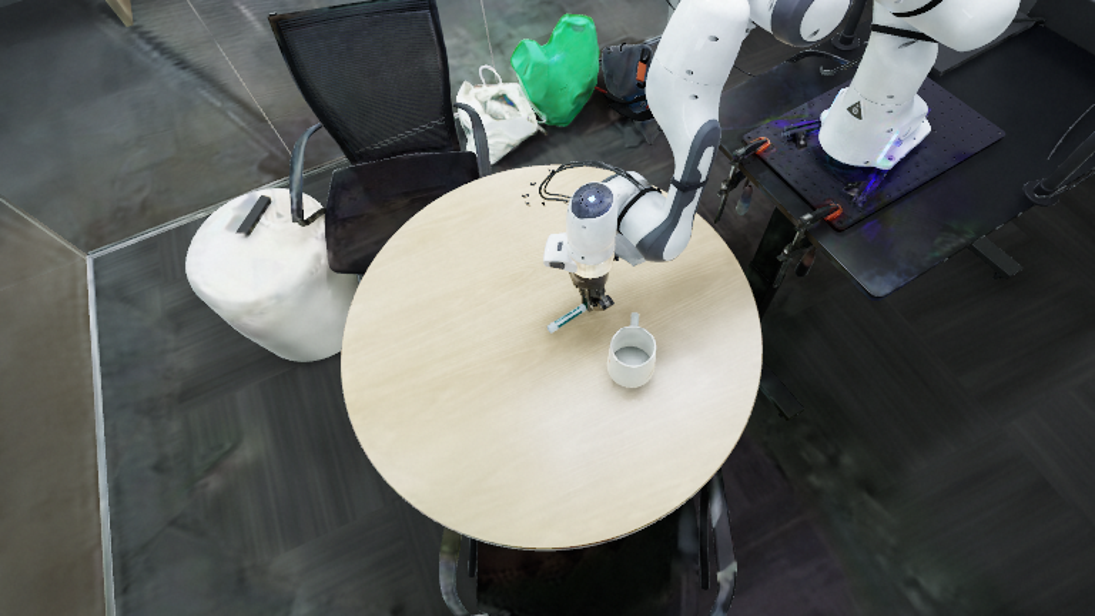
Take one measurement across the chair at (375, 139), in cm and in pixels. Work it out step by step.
Actual size ~ 58.0 cm
Edge pixels: (292, 150), (484, 127)
Size in pixels = sqrt((484 - 292)**2 + (150 - 127)**2) = 193 px
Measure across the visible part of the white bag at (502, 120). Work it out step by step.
Actual size ~ 30.4 cm
Edge pixels: (478, 84), (518, 143)
Size in pixels = sqrt((518 - 478)**2 + (143 - 84)**2) = 71 px
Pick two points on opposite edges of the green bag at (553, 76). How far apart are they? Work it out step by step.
Actual size ~ 36.1 cm
Edge pixels: (524, 94), (598, 50)
Size in pixels = sqrt((598 - 524)**2 + (94 - 50)**2) = 86 px
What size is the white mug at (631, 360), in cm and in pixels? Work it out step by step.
Actual size ~ 14.9 cm
Edge pixels: (631, 315), (631, 387)
Size in pixels = 387 - 315 = 72 px
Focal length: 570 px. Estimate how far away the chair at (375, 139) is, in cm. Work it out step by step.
Depth = focal length * actual size / size in pixels = 570 * 58.0 / 193 = 171.3 cm
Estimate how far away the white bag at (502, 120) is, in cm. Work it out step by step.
Depth = focal length * actual size / size in pixels = 570 * 30.4 / 71 = 244.1 cm
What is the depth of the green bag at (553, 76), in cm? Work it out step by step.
Depth = focal length * actual size / size in pixels = 570 * 36.1 / 86 = 239.3 cm
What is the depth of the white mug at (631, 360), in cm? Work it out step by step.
Depth = focal length * actual size / size in pixels = 570 * 14.9 / 72 = 118.0 cm
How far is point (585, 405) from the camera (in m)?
1.162
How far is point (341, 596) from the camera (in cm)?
169.9
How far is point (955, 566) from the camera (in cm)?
161.1
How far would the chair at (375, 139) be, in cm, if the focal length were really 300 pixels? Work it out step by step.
Depth = focal length * actual size / size in pixels = 300 * 58.0 / 193 = 90.2 cm
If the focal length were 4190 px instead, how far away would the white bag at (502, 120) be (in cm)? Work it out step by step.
Depth = focal length * actual size / size in pixels = 4190 * 30.4 / 71 = 1794.0 cm
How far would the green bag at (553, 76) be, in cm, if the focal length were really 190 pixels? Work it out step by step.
Depth = focal length * actual size / size in pixels = 190 * 36.1 / 86 = 79.8 cm
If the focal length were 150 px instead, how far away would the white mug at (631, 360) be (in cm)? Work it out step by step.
Depth = focal length * actual size / size in pixels = 150 * 14.9 / 72 = 31.0 cm
